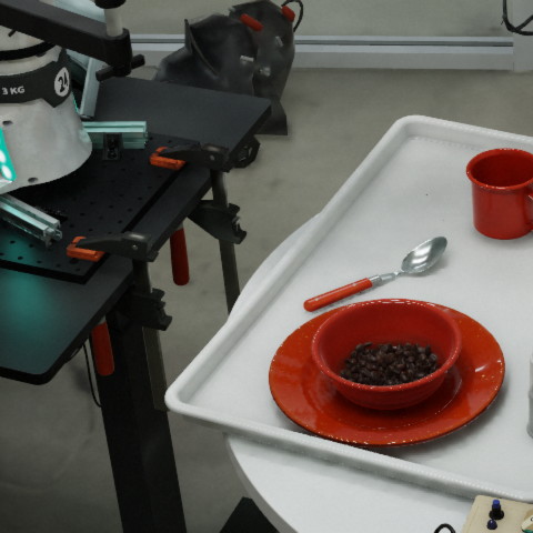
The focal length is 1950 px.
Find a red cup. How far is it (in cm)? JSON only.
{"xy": [493, 174], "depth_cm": 239.4}
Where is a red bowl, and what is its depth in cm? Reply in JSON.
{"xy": [339, 341], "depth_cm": 216.4}
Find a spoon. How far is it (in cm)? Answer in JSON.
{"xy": [435, 244], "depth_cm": 233.1}
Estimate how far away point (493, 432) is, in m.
2.070
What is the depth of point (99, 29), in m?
1.616
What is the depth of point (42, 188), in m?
2.374
